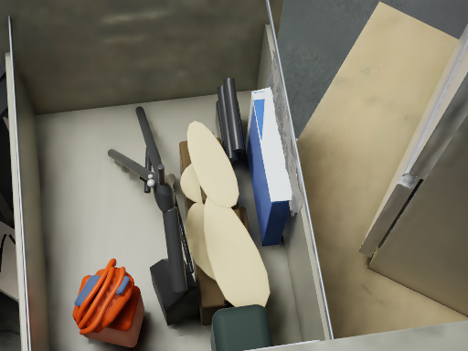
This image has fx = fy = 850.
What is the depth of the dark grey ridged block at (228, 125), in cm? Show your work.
Actual size ≈ 9.9 cm
Edge pixels: (222, 86), (234, 160)
Size in the image = √((234 − 222)² + (160 − 86)²) = 75 px
Depth = focal length × actual size / size in the image = 850 × 9.9 / 75 = 112.2 cm
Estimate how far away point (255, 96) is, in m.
1.045
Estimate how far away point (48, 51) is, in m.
1.058
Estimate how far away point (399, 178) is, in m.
0.999
